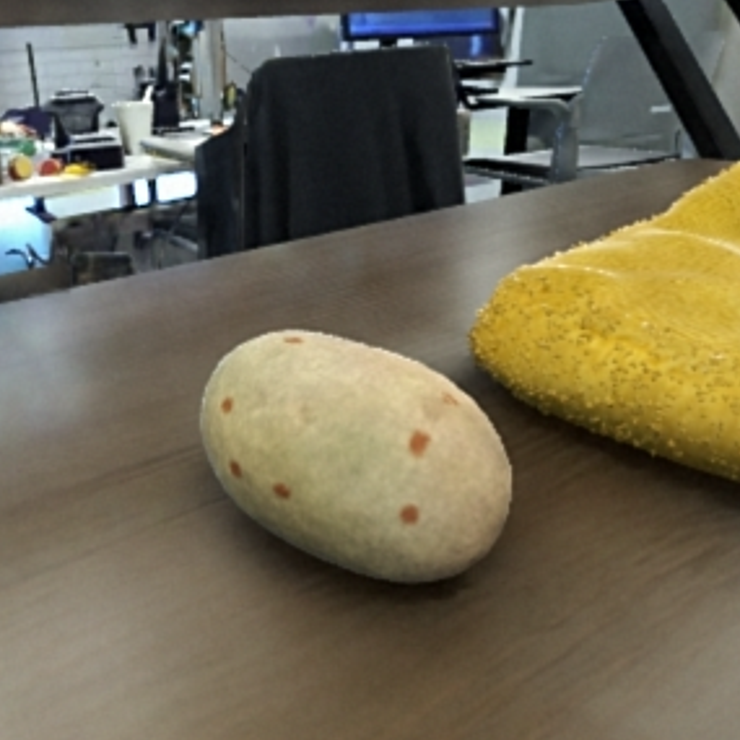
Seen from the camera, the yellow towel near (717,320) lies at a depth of 16.9 centimetres.
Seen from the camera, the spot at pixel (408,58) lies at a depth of 118.1 centimetres.
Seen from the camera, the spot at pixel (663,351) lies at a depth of 15.6 centimetres.
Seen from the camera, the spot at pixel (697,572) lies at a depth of 13.5 centimetres.
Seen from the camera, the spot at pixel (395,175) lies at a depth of 124.0 centimetres.
